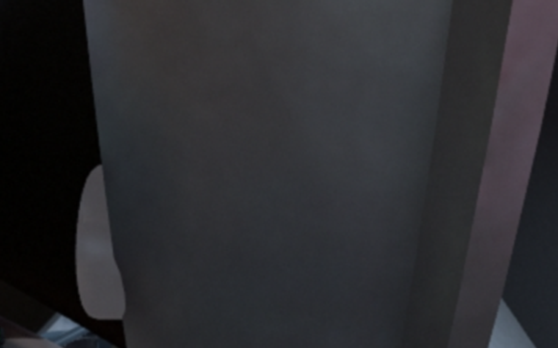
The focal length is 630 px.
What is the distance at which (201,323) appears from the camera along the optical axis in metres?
0.06

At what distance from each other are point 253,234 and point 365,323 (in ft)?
0.04

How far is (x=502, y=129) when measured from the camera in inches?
1.55

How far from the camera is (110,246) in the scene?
6.1cm

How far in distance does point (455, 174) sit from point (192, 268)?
2.3cm

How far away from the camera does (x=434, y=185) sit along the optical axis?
1.78 inches

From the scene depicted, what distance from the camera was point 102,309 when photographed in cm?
6.4

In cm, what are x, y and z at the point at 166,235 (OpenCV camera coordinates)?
(-1.0, 0.5, 5.4)

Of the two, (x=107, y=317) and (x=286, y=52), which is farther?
(x=107, y=317)

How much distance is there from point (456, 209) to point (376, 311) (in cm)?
1.3

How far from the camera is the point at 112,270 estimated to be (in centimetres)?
6.2

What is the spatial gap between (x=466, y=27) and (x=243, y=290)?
0.03 m

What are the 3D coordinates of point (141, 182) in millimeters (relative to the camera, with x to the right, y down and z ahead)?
(-12, 1, 53)

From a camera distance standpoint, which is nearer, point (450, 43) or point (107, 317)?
point (450, 43)

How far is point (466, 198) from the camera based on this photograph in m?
0.04

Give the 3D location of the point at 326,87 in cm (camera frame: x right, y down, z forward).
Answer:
(0.3, -0.6, 4.3)

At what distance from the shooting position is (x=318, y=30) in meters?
0.04

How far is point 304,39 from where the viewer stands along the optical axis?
0.04m
